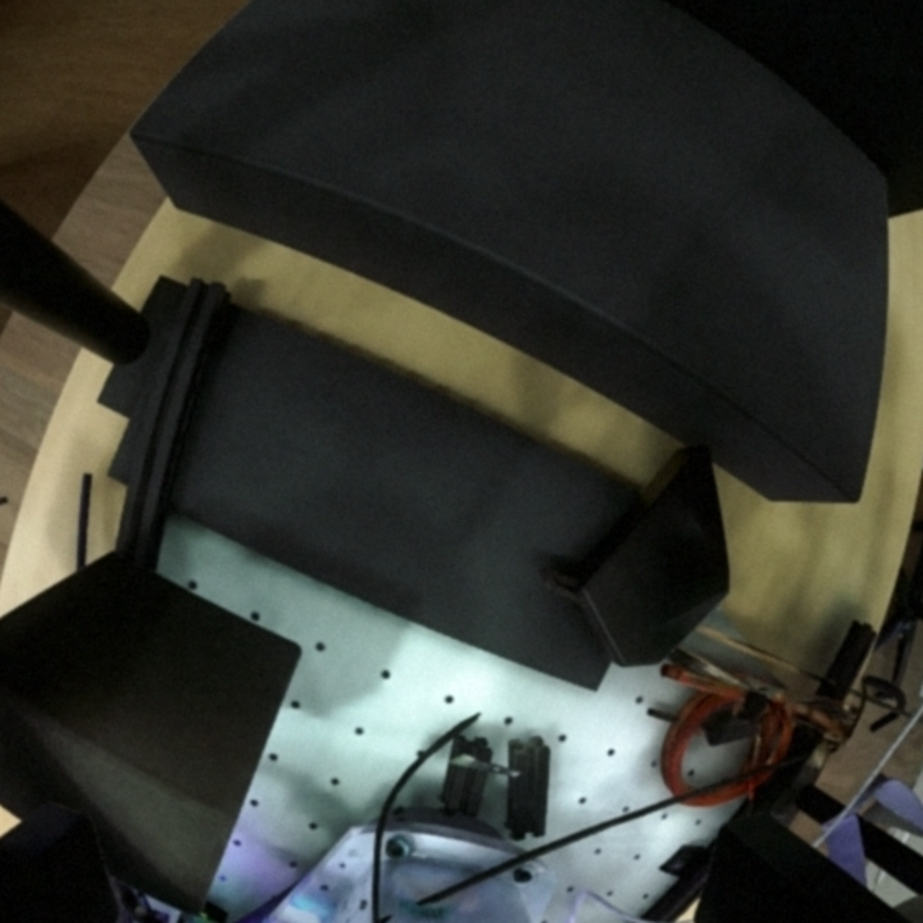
the dark angular block at column 648, row 569 in-plane gripper correction - Right 125 mm and up 25 mm.
the spot at column 666, row 209 in-plane gripper correction - Right 126 mm and up 208 mm.
the spot at column 587, row 550 in-plane gripper correction - Right 96 mm and up 36 mm.
